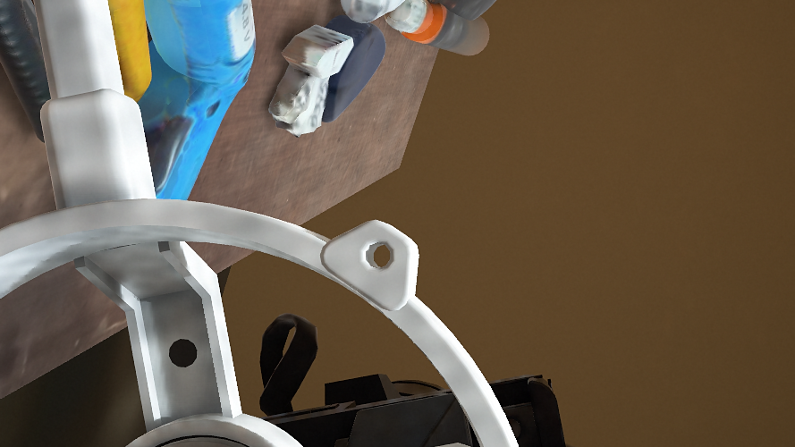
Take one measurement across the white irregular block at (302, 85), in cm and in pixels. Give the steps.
Actual size ≈ 8.8 cm
Edges: (284, 129), (326, 28)
Apparent size = √((326 − 284)² + (129 − 28)²) = 109 px
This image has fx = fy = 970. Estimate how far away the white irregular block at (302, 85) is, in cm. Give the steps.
Distance from the camera = focal length × actual size ÷ apparent size = 970 × 8.8 ÷ 109 = 78.3 cm
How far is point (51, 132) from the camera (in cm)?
11.3
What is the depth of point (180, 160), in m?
0.50
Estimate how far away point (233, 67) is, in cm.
49.2
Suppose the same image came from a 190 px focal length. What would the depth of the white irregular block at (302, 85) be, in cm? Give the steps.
Distance from the camera = focal length × actual size ÷ apparent size = 190 × 8.8 ÷ 109 = 15.3 cm
